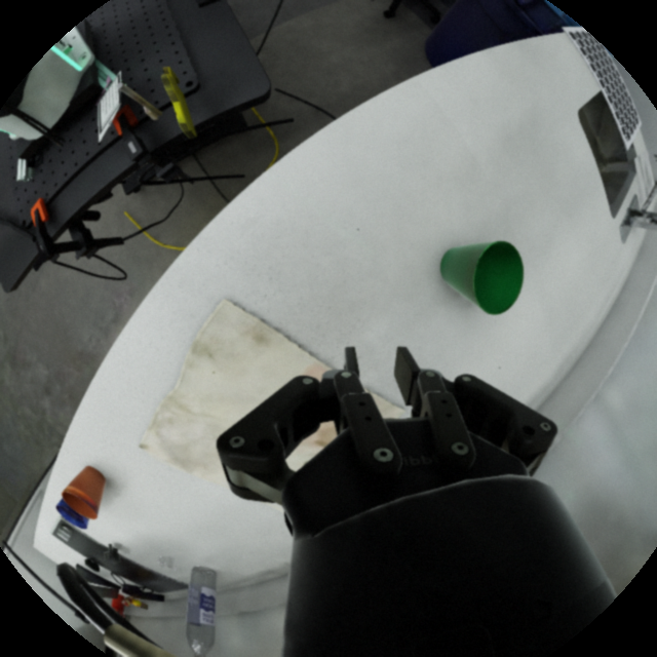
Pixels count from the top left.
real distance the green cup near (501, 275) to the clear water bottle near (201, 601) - 90.9 cm.
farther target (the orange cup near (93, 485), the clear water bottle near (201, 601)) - The clear water bottle.
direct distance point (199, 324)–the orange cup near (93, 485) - 38.9 cm.
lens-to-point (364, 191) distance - 26.7 cm.
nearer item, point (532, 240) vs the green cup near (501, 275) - The green cup near (501, 275).
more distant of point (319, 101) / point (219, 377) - Point (319, 101).
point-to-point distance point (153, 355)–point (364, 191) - 31.3 cm.
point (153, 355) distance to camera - 28.5 cm.
